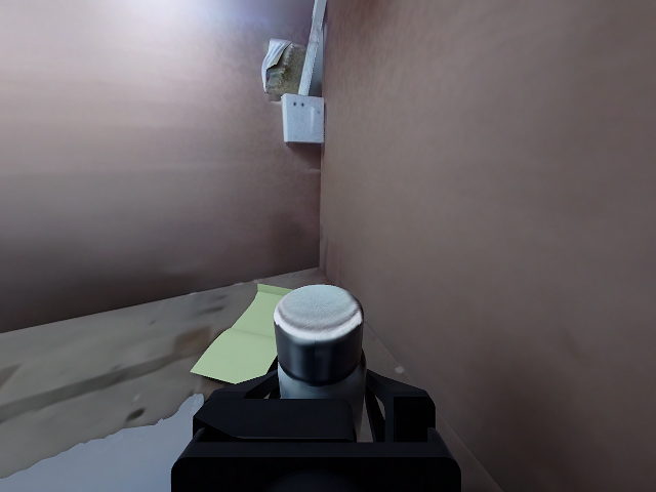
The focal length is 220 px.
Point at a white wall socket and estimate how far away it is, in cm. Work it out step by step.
Pixel: (308, 130)
Edge pixels: (282, 118), (323, 118)
Span in the image = 323 − 282 = 41 px
True span ≈ 8.9 cm
Distance = focal length × true span / span in the image = 220 × 8.9 / 41 = 47.8 cm
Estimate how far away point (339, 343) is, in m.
0.121
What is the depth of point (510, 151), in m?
0.186
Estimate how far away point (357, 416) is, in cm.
15.5
